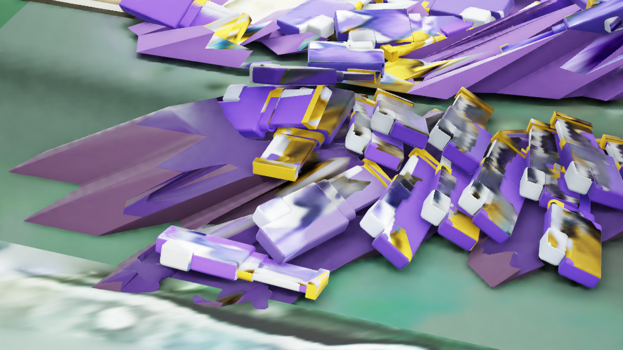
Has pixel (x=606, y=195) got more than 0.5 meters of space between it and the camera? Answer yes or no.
yes
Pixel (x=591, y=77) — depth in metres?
Somewhere near 1.267 meters.
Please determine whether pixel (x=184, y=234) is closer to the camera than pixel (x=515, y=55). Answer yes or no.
yes
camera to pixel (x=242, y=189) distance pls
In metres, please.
Estimated at 1.115 meters.
